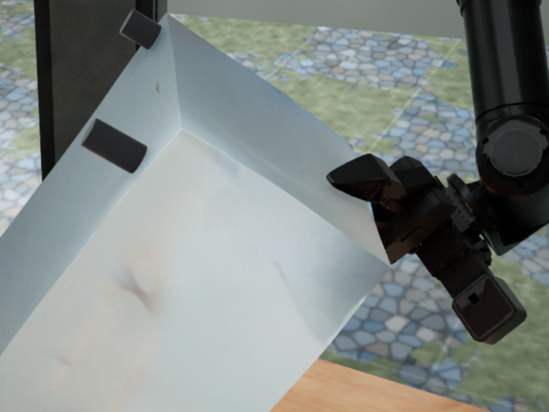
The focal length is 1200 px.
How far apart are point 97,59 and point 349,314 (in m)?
0.680

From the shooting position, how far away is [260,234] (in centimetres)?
83.1

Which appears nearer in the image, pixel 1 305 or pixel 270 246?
pixel 270 246

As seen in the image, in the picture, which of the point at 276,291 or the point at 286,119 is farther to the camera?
the point at 286,119

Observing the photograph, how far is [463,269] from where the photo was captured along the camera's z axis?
41.37 inches

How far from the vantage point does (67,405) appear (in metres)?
0.884

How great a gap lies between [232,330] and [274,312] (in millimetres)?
35

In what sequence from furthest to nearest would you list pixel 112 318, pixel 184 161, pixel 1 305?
pixel 1 305
pixel 112 318
pixel 184 161

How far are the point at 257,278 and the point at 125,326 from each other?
0.101 meters

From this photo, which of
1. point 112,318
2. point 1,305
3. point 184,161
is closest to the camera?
point 184,161

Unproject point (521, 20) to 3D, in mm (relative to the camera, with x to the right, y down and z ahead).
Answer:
(234, -176, 1138)

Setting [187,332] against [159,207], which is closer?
[159,207]

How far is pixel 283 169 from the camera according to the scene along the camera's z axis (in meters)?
0.887

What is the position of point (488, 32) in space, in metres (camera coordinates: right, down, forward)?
(0.204, -0.165, 1.141)

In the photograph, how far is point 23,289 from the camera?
2.929 ft

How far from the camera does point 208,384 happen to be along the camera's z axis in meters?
0.894

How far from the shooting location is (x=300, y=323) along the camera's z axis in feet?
2.867

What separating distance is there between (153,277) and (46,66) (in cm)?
68.5

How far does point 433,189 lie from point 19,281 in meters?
0.349

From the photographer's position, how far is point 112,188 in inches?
32.94

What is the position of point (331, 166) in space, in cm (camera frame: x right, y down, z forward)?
(4.5, -3.2, 95.6)

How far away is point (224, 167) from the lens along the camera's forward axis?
80.3 cm

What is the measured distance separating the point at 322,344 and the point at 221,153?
17.8 cm
